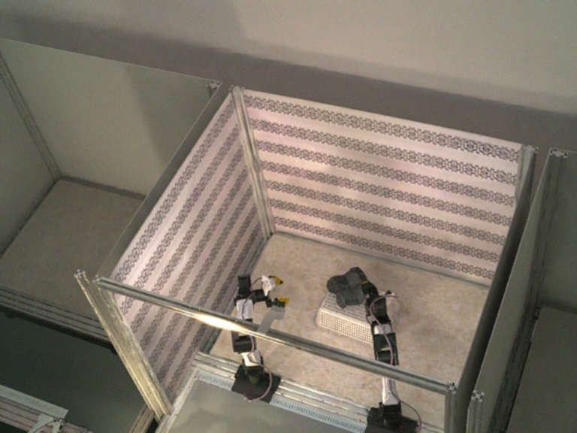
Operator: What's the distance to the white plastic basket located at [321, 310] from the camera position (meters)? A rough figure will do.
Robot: 3.7 m.
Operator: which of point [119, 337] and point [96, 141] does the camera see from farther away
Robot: Point [96, 141].
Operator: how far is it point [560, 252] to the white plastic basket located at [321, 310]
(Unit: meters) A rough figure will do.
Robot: 1.0 m.
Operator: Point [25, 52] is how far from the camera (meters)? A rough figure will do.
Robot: 3.9 m.
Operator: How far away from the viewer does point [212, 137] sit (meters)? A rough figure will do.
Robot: 3.4 m.
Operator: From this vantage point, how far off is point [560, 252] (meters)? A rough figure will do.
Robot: 3.4 m.
